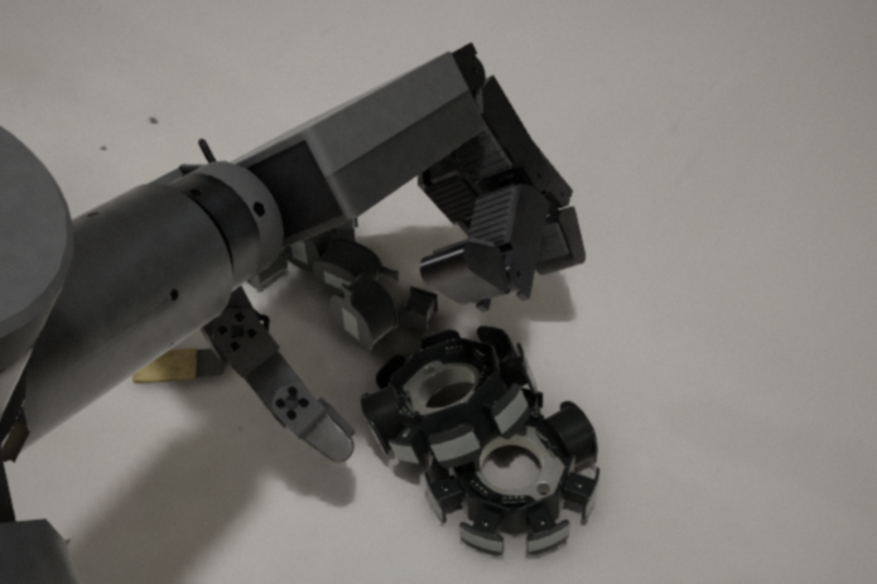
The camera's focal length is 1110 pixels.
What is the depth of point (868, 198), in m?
0.653
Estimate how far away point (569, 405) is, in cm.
54.1
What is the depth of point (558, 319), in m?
0.608
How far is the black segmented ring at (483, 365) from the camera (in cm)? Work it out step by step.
Actual span ≈ 8.3 cm
Edges: (376, 439), (526, 356)
Span in the image = sqrt((526 - 376)^2 + (439 - 356)^2) = 171 px
Depth = focal length * actual span / span in the image = 1110 * 8.3 / 171 = 53.9 cm
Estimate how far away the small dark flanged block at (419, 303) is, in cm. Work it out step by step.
Actual span ≈ 2.1 cm
Edges: (412, 326), (424, 290)
Span in the image = sqrt((424 - 412)^2 + (326 - 290)^2) = 38 px
Depth = focal length * actual span / span in the image = 1110 * 2.1 / 38 = 61.3 cm
